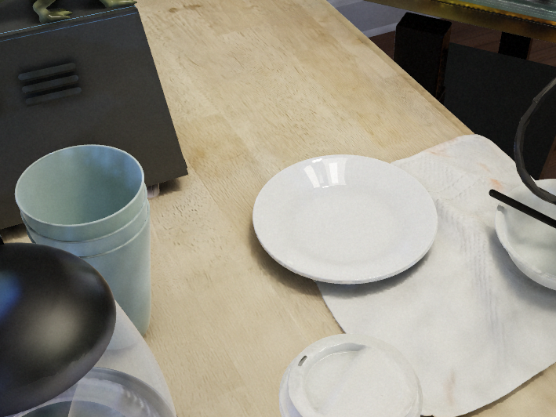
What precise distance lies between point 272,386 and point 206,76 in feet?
1.488

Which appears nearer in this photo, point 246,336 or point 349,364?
point 349,364

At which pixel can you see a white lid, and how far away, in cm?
(330, 388), 49.4 cm

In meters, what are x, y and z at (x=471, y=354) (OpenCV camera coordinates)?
(0.159, 0.120, 0.643)

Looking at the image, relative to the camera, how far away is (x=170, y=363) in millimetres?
653

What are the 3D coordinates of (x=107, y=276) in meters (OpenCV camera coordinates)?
(-0.123, 0.049, 0.583)

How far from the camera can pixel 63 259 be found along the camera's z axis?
446 mm

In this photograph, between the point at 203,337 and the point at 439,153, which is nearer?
the point at 203,337

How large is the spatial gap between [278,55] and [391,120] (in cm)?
18.8

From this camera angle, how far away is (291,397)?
482mm

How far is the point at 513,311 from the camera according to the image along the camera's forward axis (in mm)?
667

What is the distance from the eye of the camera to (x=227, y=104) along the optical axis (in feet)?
3.019

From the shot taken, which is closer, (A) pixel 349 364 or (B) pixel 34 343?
(B) pixel 34 343

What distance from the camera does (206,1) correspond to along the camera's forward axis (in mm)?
1099

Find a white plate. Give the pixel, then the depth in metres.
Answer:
(364, 201), 0.780 metres

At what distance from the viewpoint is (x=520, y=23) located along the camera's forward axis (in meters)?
1.152

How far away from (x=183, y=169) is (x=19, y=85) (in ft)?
0.603

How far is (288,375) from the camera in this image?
0.498m

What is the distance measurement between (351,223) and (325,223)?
2.5cm
